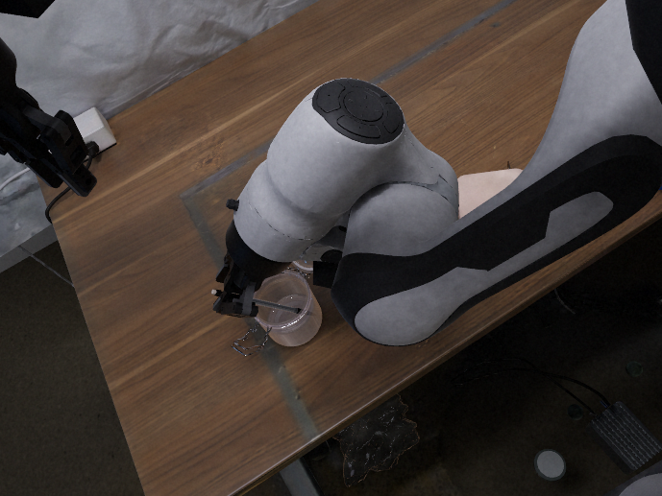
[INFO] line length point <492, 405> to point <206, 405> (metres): 0.99
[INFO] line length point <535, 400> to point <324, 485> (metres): 0.61
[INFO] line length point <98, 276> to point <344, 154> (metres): 0.61
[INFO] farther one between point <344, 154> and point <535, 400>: point <535, 400>
